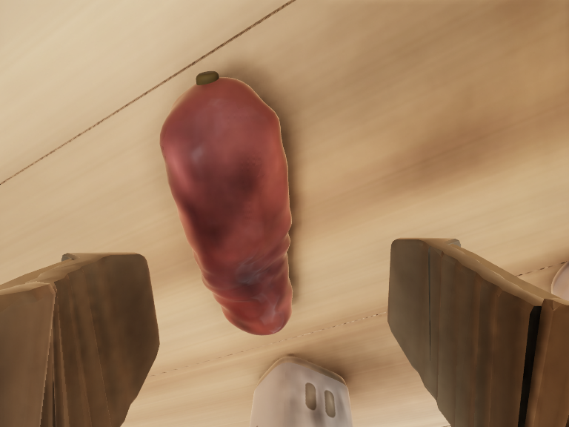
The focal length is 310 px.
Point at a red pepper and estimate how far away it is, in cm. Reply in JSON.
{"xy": [231, 151], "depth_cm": 9.9}
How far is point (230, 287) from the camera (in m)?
0.133
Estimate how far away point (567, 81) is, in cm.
11.2
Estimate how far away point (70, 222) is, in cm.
15.8
